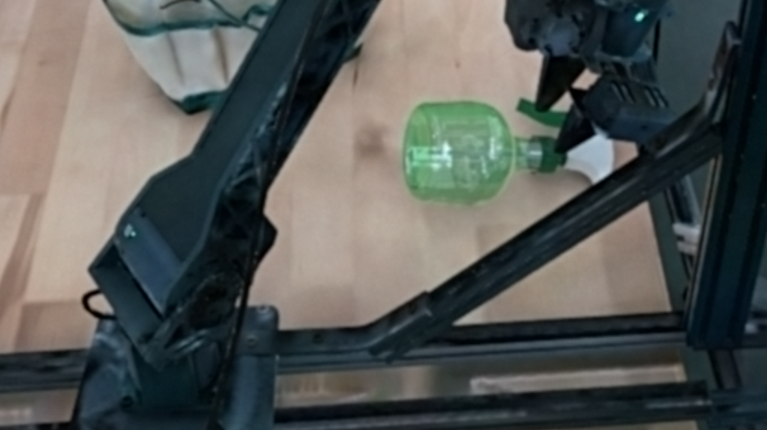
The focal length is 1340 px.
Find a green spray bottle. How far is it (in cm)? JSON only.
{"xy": [438, 167], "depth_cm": 98.5}
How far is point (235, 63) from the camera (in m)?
1.087
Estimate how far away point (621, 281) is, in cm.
100.0
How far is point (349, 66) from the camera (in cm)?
116.4
